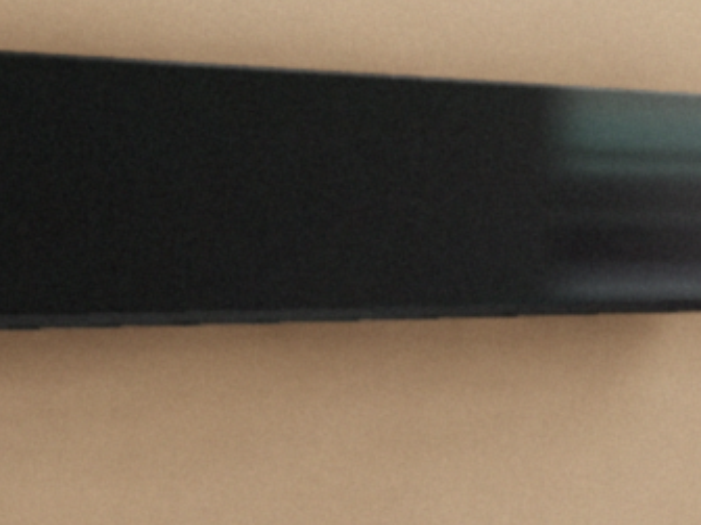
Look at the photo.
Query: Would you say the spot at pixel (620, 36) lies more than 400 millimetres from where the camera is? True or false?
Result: false
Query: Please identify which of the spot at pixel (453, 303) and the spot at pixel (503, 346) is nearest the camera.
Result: the spot at pixel (453, 303)
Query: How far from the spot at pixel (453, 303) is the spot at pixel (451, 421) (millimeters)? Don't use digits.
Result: thirty-seven millimetres
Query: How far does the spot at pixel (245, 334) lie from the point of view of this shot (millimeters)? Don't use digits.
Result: two hundred twenty-three millimetres
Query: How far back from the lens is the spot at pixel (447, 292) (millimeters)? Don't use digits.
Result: two hundred fourteen millimetres
